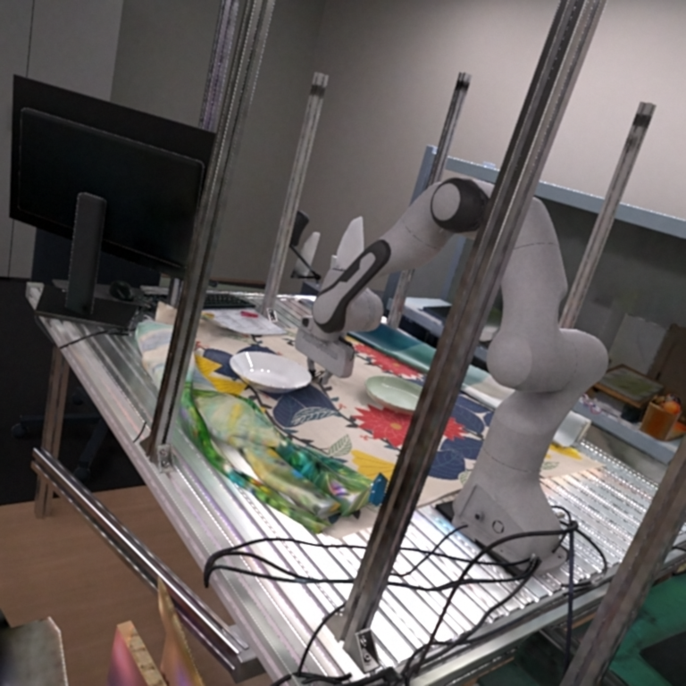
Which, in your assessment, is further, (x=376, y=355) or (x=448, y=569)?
(x=376, y=355)

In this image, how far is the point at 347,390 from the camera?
160.8 centimetres

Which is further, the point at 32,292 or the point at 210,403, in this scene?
the point at 32,292

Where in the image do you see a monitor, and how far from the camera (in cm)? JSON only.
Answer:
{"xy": [87, 184], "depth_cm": 153.1}

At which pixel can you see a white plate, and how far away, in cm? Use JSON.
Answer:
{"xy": [251, 363], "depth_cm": 156.5}

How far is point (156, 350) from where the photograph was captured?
1.413 m

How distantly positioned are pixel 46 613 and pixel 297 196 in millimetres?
1344

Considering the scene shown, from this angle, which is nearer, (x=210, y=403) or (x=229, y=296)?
(x=210, y=403)

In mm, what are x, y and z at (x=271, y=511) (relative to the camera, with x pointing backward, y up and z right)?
(-1037, -282, -119)

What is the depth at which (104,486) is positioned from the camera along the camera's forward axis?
2.168 m

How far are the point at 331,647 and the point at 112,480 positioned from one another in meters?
1.633

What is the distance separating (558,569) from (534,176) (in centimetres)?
77.0

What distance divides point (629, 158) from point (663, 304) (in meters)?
1.271

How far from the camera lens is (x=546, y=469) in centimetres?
147.2

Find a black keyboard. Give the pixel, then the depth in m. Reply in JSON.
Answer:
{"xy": [214, 301], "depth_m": 1.938}

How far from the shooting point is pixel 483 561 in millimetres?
1063

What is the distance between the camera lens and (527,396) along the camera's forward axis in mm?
1117

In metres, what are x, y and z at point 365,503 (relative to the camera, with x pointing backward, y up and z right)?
(-1.126, -0.291, 0.041)

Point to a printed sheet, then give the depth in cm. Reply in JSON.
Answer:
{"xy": [233, 319], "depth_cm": 188.1}

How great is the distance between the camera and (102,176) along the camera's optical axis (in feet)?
4.955

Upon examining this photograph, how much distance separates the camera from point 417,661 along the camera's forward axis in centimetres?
81.6
